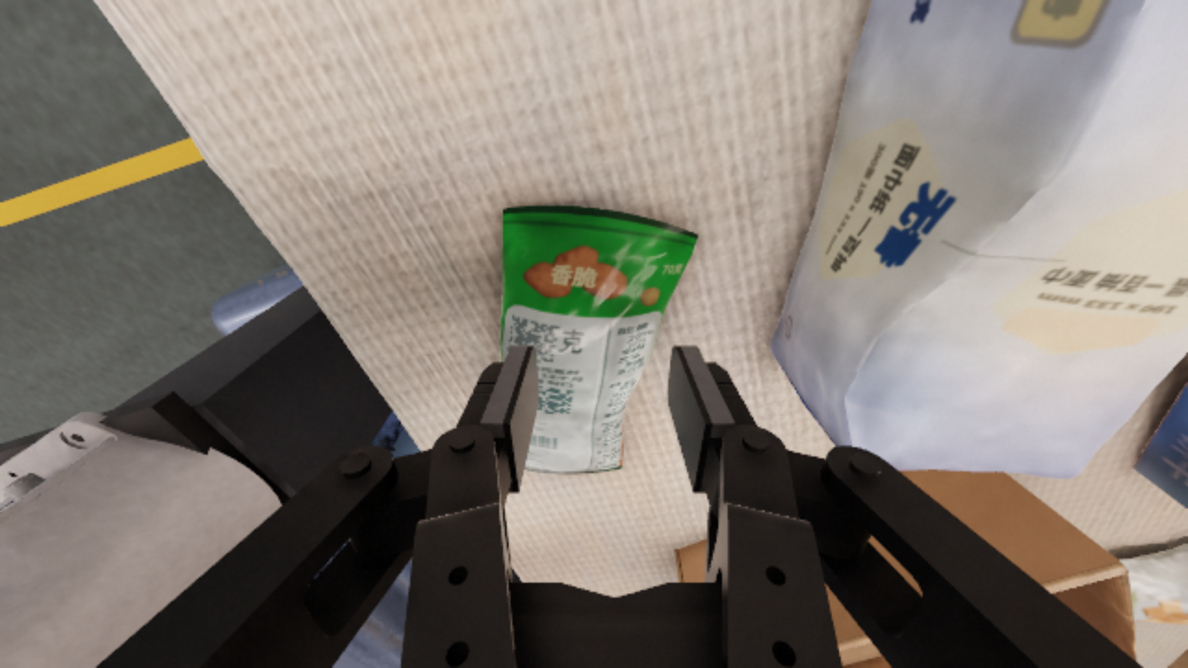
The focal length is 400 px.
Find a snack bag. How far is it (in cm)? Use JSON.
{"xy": [609, 268], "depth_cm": 20.9}
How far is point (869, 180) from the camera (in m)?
0.174
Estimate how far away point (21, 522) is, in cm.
22.9
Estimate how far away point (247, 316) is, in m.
0.746
